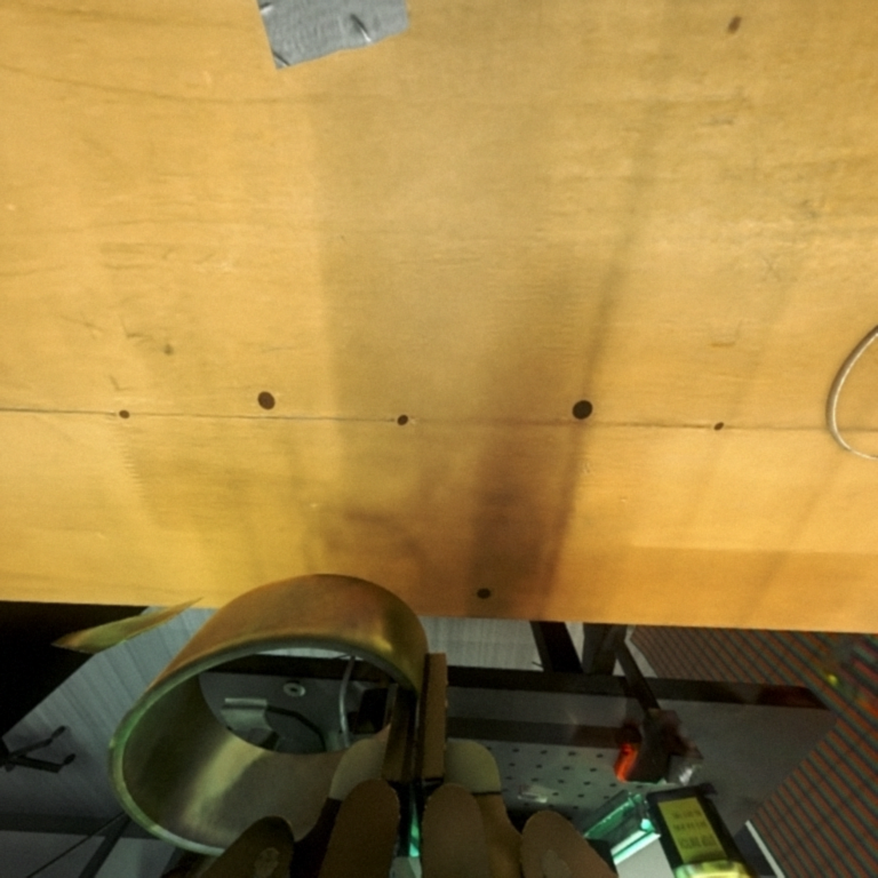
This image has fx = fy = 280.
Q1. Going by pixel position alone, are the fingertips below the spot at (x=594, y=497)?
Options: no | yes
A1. yes

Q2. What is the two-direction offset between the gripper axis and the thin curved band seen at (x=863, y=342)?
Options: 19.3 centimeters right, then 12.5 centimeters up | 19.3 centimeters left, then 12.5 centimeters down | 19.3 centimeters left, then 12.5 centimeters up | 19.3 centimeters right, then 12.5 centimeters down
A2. 19.3 centimeters right, then 12.5 centimeters up

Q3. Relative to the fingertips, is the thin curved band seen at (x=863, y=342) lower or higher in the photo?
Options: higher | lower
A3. higher

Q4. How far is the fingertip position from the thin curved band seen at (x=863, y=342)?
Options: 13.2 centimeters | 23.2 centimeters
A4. 23.2 centimeters

